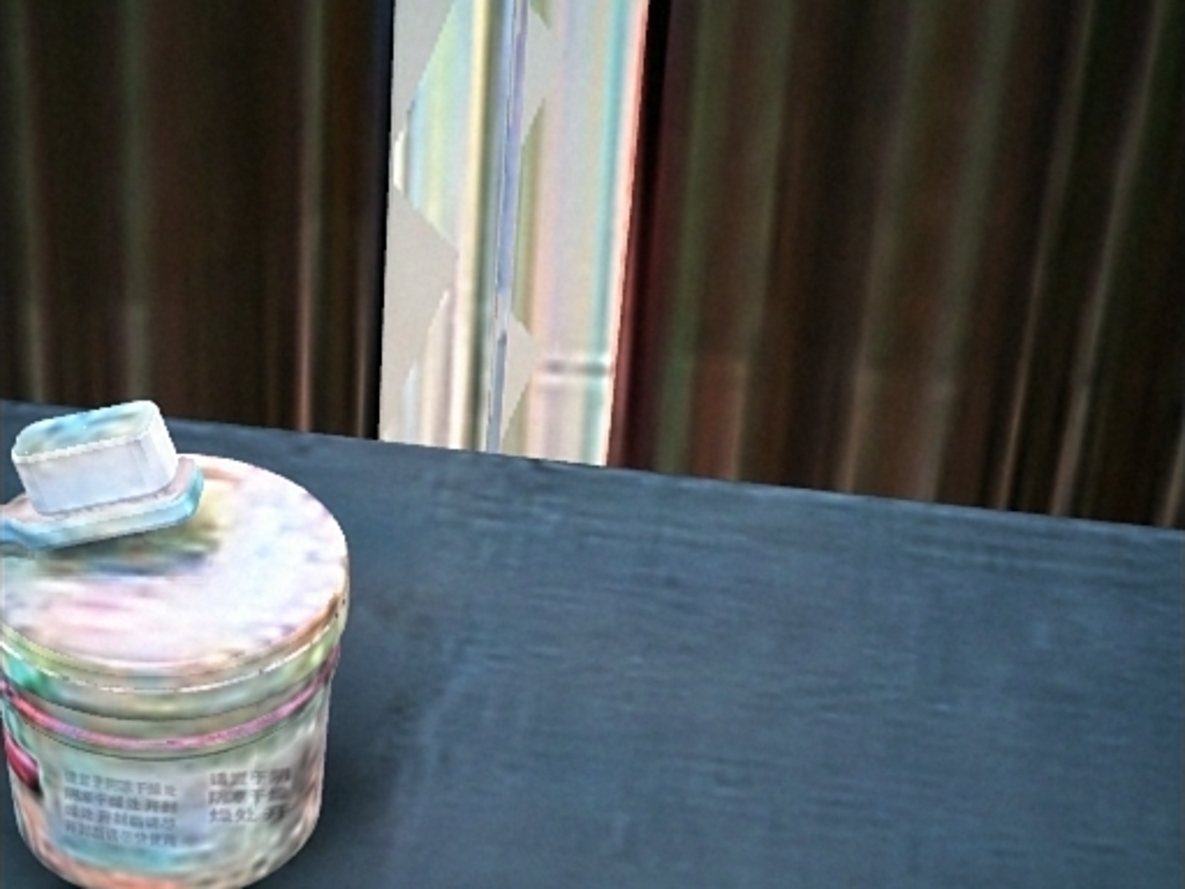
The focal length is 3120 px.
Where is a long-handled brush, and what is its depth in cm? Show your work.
Pixel: (140, 487)
Edge pixels: (82, 412), (107, 537)
Size in the image = √((107 - 82)² + (537 - 412)²) = 127 px
Real size ≈ 1.8 cm
Distance = focal length · real size / size in the image = 3120 · 1.8 / 127 = 44.2 cm
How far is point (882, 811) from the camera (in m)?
0.48
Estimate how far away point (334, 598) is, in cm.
44.1
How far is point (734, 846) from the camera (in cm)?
47.2
